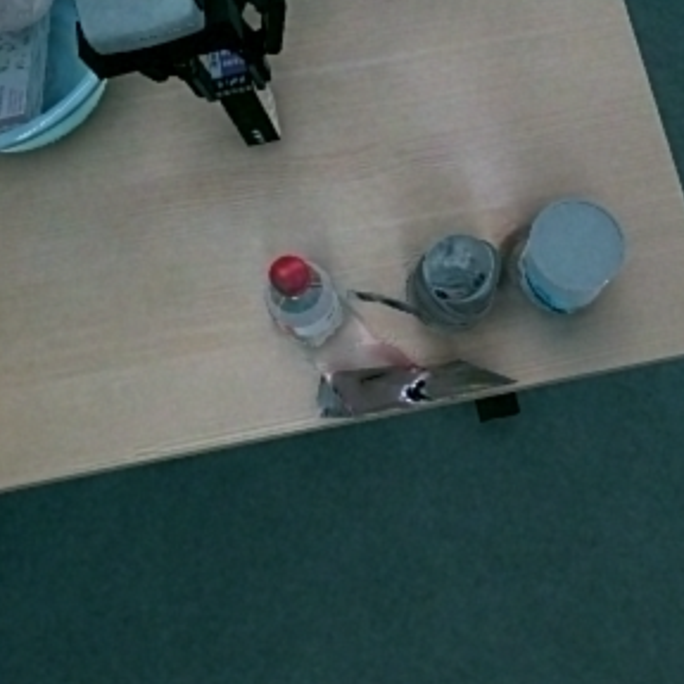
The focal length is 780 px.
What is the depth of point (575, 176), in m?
0.704
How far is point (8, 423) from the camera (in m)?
0.620
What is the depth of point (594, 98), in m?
0.729
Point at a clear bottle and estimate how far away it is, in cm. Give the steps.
Position in the image: (298, 314)
Edges: (275, 322), (334, 291)
Apparent span = sqrt((334 - 275)**2 + (322 - 291)**2) = 67 px
Physical span ~ 5.0 cm
Depth = focal length * physical span / apparent span = 780 * 5.0 / 67 = 58.2 cm
